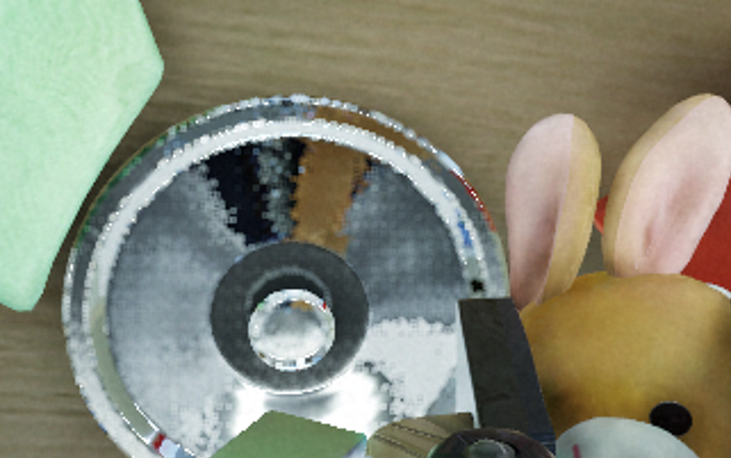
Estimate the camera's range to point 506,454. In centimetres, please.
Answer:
12 centimetres.
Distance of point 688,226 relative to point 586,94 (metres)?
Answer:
0.13 metres.
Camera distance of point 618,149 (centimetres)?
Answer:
30 centimetres.
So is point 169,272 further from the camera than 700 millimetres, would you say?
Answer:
No.
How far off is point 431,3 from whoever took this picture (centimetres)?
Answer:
28 centimetres.
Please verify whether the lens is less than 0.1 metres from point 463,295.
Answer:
No.
